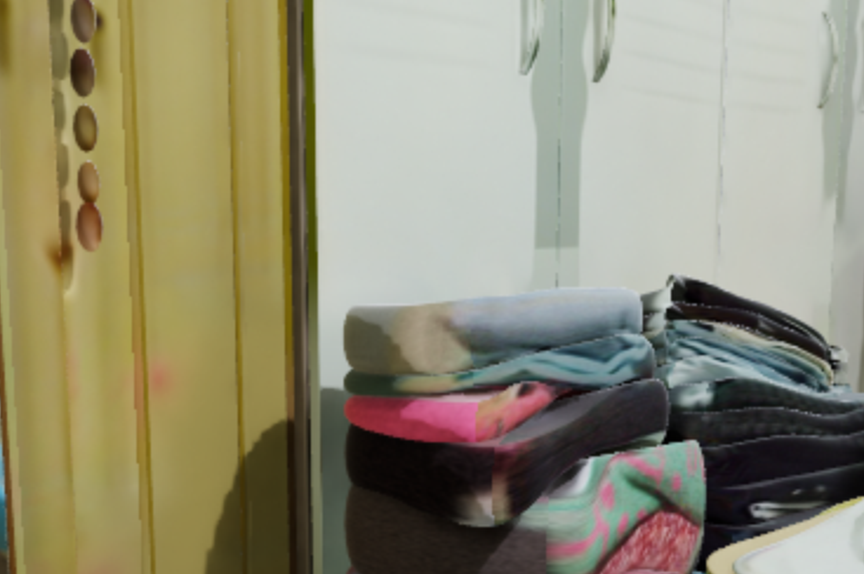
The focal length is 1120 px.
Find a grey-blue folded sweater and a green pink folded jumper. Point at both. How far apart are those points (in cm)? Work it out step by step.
Grey-blue folded sweater: at (530, 335), depth ≈ 111.4 cm
Green pink folded jumper: at (589, 511), depth ≈ 102.9 cm
Offset in the image plane ≈ 17.1 cm
Depth offset = 111.4 − 102.9 = 8.5 cm
Distance = √(offset in the image plane² + depth offset²) = √(17.1² + 8.5²) = 19.1 cm
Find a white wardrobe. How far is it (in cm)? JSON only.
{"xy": [794, 262], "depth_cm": 211.9}
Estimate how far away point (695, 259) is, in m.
1.862
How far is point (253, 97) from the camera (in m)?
1.226
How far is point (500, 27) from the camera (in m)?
1.453
